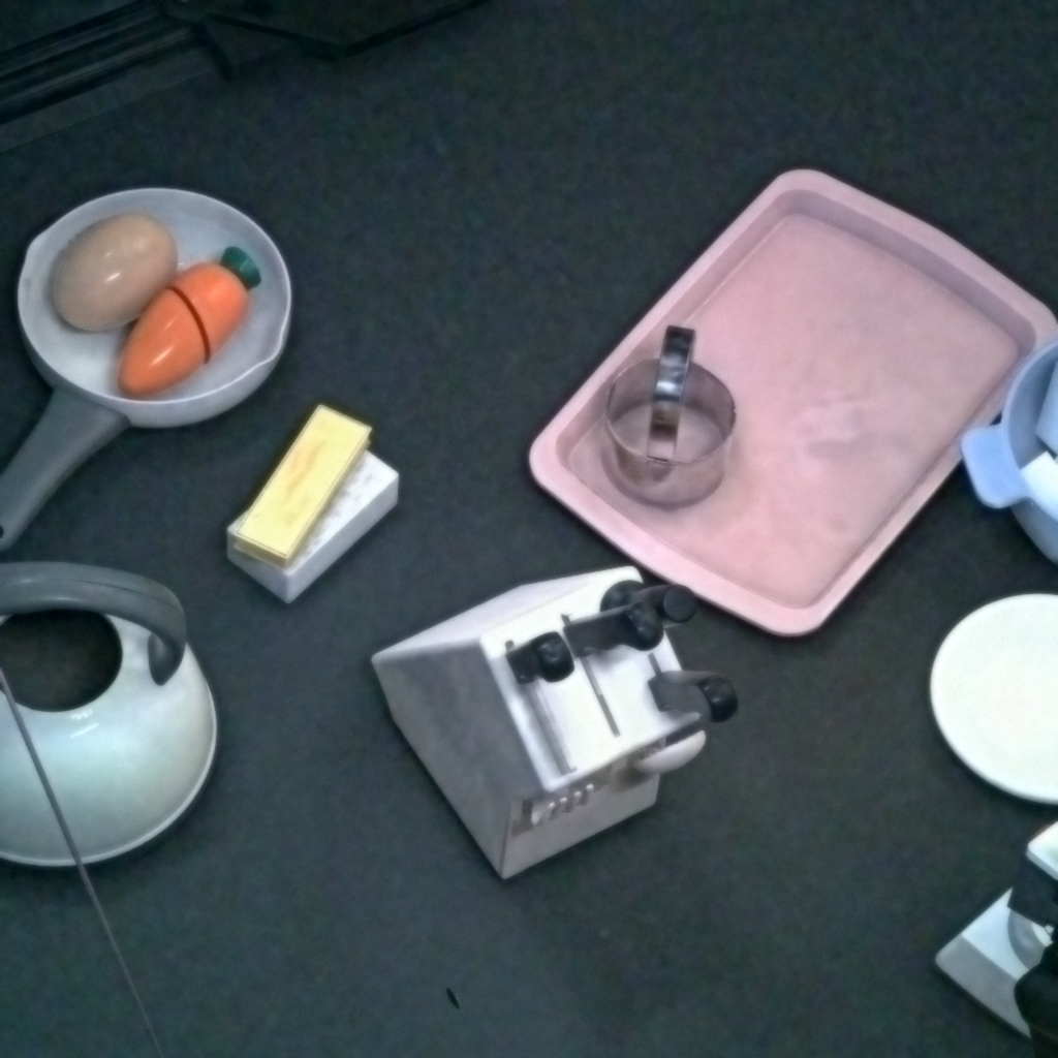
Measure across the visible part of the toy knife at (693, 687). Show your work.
True size ≈ 1.6 cm
Opposite edges: (692, 713), (694, 671)
Apparent size = sqrt((694 - 692)^2 + (713 - 671)^2) = 42 px
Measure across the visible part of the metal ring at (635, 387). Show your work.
True size ≈ 5.6 cm
Opposite edges: (605, 405), (733, 430)
Apparent size = sqrt((733 - 605)^2 + (430 - 405)^2) = 130 px
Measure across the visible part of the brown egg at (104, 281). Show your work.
True size ≈ 5.9 cm
Opposite edges: (66, 320), (162, 224)
Apparent size = sqrt((162 - 66)^2 + (320 - 224)^2) = 136 px
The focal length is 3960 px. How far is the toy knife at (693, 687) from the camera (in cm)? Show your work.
Depth = focal length * true size / apparent size = 3960 * 1.6 / 42 = 150.9 cm
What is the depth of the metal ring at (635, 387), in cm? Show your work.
Depth = focal length * true size / apparent size = 3960 * 5.6 / 130 = 170.6 cm
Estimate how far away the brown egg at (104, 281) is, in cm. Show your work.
Depth = focal length * true size / apparent size = 3960 * 5.9 / 136 = 171.8 cm
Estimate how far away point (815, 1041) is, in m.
1.549
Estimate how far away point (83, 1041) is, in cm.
152.9
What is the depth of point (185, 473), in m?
1.681
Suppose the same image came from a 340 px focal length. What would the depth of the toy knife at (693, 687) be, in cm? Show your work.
Depth = focal length * true size / apparent size = 340 * 1.6 / 42 = 13.0 cm
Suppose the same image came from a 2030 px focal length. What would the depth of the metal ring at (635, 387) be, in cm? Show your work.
Depth = focal length * true size / apparent size = 2030 * 5.6 / 130 = 87.4 cm
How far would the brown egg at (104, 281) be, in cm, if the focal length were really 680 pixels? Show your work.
Depth = focal length * true size / apparent size = 680 * 5.9 / 136 = 29.5 cm
